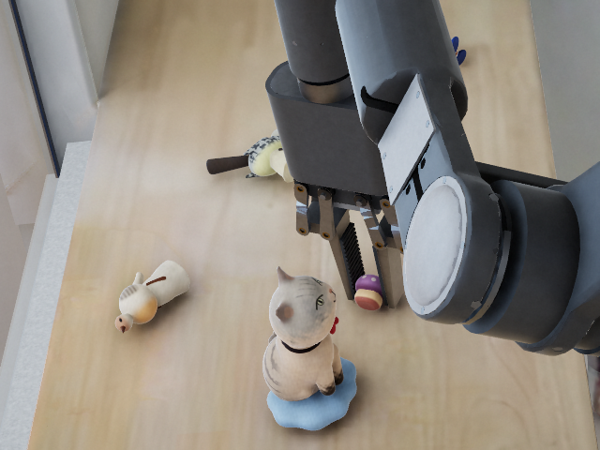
Input: Distance of the cat figurine @ x=300, y=321 from the lens? Roughly is fine.
Output: 1.2 meters
Input: Say the depth of the small purple figurine @ x=373, y=300. Roughly is fine.
Output: 1.3 meters
Input: Find the distance between point x=350, y=298 and the camera. Roughly is fine.
Output: 1.3 meters
Input: How far does point x=504, y=2 lie from the point of view of this shot? Roughly is fine.
Output: 1.7 meters
Input: distance camera point x=375, y=323
Roughly is fine.
Output: 1.3 meters
Input: Is the gap between the camera and point x=41, y=427 smaller than 2 meters? Return a boolean.
Output: true
Input: From the camera, how far is point x=245, y=51? Roughly is fine.
Output: 1.7 meters
Input: How far is point x=322, y=370 from where the picture was taken? Roughly is fine.
Output: 1.2 meters
